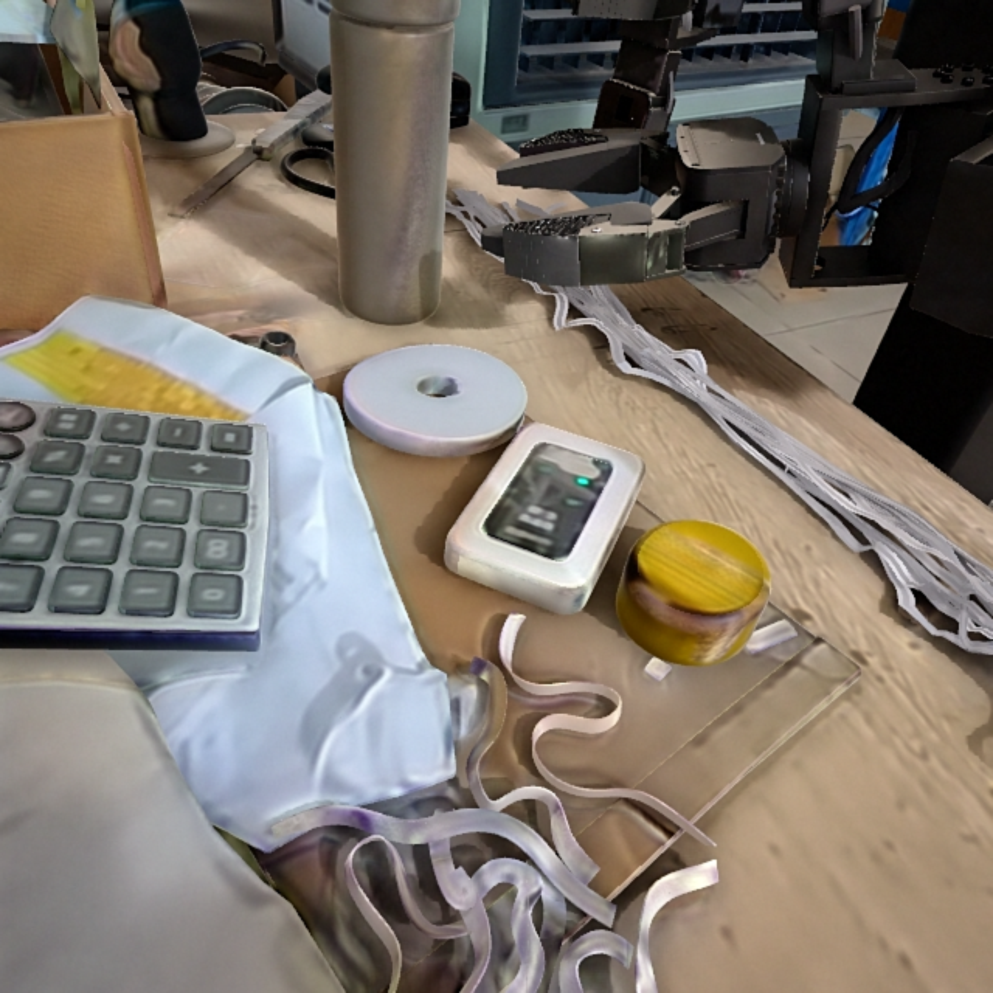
Before I do anything, I need to know how wide the white rounded rectangular box @ column 554, row 489 is.
~6.2 centimetres
I'm about to grab the short yellow cylinder @ column 695, row 610. How wide is it?
~5.2 centimetres
Between the white rounded rectangular box @ column 554, row 489 and the steel flask @ column 410, row 166, which is nearer the lens?
the white rounded rectangular box
Give the 3D distance separating the white rounded rectangular box @ column 554, row 489 and the steel flask @ column 410, row 166.
~19.2 centimetres
Guess the length of the steel flask @ column 410, row 166.
~15.3 centimetres
Not the length, the width: how wide is the steel flask @ column 410, row 166?
~5.8 centimetres
